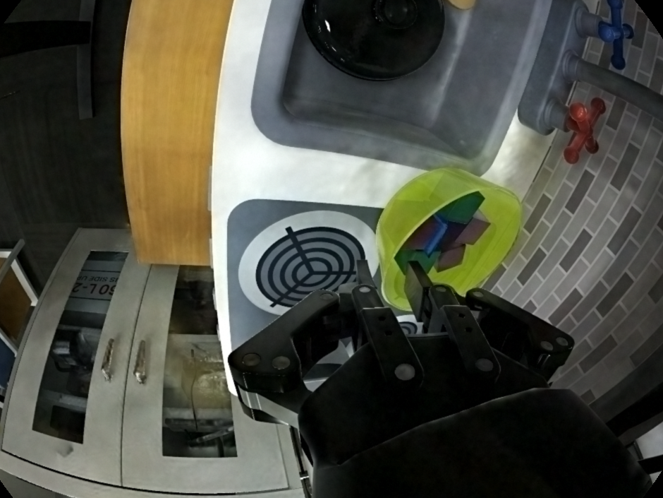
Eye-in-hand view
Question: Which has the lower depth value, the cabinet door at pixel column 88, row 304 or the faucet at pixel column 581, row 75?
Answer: The faucet.

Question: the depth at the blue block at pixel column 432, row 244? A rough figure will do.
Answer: Roughly 19 centimetres.

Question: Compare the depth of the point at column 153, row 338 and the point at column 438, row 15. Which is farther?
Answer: The point at column 153, row 338.

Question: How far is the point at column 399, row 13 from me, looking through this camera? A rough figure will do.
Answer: Roughly 13 centimetres.

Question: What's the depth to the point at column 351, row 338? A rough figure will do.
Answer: Roughly 13 centimetres.

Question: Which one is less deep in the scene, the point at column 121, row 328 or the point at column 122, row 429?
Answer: The point at column 122, row 429.

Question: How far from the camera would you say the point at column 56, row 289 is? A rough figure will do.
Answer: Roughly 64 centimetres.

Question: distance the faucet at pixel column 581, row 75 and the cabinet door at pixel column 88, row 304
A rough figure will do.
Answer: Roughly 119 centimetres.

